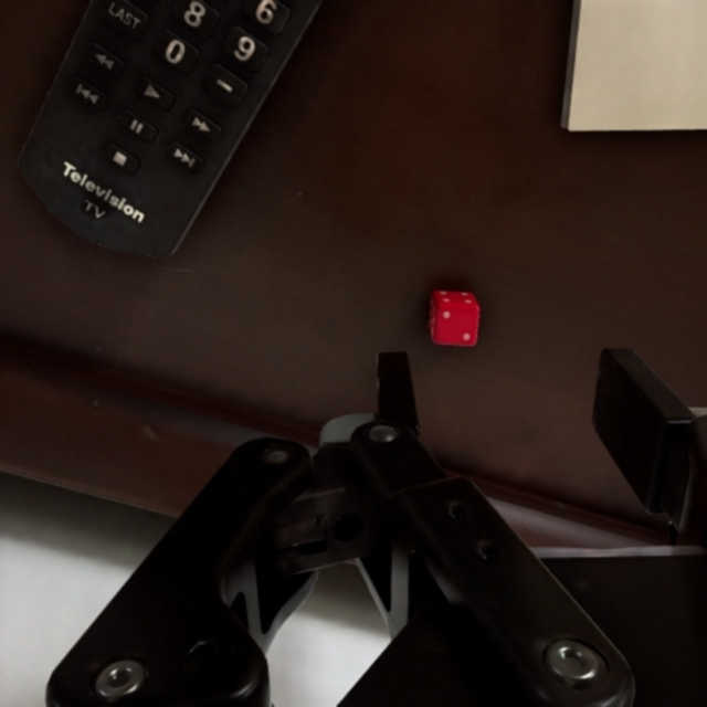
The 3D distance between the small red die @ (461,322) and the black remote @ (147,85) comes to 115 mm.
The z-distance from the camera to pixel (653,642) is 84 mm.
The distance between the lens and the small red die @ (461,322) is 228 mm.
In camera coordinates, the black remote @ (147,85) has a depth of 188 mm.
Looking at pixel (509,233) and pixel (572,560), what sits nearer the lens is pixel (572,560).
